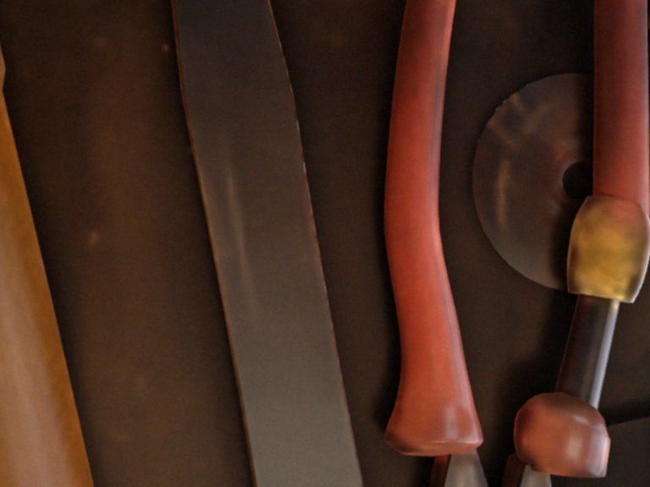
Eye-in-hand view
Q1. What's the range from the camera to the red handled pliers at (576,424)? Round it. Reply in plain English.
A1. In this image, the depth of the red handled pliers at (576,424) is roughly 21 cm.

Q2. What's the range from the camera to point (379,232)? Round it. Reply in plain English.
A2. In this image, the depth of point (379,232) is roughly 23 cm.

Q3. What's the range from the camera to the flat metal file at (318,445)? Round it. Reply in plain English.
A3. In this image, the depth of the flat metal file at (318,445) is roughly 22 cm.

